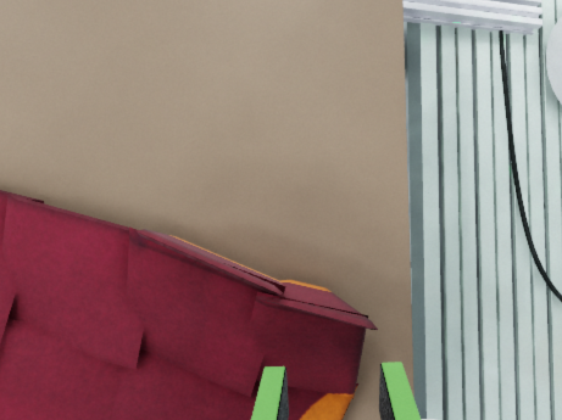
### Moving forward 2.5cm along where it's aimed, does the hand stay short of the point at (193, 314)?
yep

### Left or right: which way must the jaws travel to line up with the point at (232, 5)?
Left, no doubt.

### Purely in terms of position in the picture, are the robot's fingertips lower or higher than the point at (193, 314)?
The robot's fingertips are lower in the picture.

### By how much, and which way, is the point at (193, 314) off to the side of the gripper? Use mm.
Approximately 71mm left.

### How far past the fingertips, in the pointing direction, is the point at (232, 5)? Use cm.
About 15.4cm, forward only.

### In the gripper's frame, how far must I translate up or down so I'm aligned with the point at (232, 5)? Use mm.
It's 175mm up in the gripper's frame.

